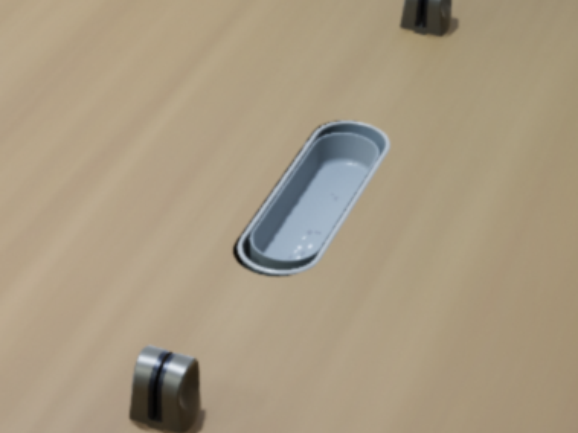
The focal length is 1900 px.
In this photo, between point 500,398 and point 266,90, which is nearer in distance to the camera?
point 500,398

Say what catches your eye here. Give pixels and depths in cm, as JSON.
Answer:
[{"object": "grey oval tray", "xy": [284, 229], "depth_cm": 149.0}, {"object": "grey clip", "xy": [176, 388], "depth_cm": 122.2}]

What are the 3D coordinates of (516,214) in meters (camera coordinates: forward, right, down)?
(1.481, 0.176, -0.002)

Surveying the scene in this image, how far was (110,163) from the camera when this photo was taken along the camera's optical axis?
59.29 inches

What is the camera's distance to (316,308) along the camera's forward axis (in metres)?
1.37

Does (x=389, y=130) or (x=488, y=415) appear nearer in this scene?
(x=488, y=415)

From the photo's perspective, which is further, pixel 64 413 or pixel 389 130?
pixel 389 130

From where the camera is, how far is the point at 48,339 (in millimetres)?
1320

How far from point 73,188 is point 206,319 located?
0.19m

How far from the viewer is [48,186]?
4.840 ft

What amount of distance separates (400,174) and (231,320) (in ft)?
0.78

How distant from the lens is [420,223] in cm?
146.2

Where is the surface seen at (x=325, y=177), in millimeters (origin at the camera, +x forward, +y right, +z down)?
(1554, 30, -32)

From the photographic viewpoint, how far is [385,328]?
4.437ft

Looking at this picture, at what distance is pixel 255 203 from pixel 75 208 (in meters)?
0.14

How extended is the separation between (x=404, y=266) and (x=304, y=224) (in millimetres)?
114

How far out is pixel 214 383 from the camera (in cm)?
129.0

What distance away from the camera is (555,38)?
1712 mm
